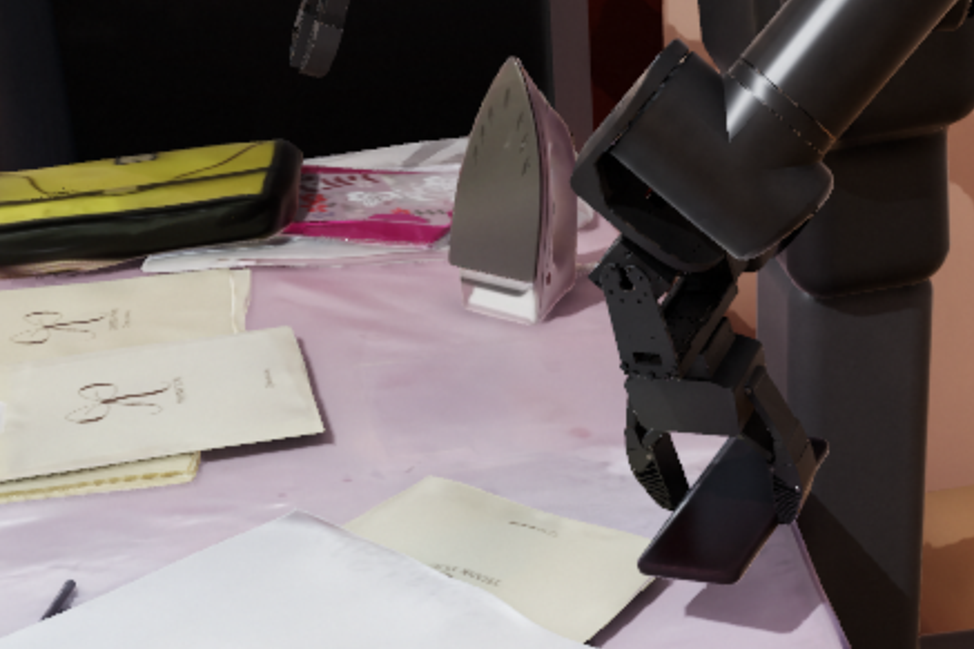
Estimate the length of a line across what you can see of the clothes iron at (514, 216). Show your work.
Physical size ≈ 23.8 cm
Edge pixels: (490, 85), (534, 325)
Size in the image = √((534 − 490)² + (325 − 85)²) = 244 px
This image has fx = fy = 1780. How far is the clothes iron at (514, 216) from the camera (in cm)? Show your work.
Distance from the camera = focal length × physical size / size in the image = 1780 × 23.8 / 244 = 173.6 cm
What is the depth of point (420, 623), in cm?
122.7
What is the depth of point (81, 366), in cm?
165.5
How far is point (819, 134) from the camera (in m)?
1.024
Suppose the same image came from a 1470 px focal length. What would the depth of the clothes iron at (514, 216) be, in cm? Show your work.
Distance from the camera = focal length × physical size / size in the image = 1470 × 23.8 / 244 = 143.4 cm
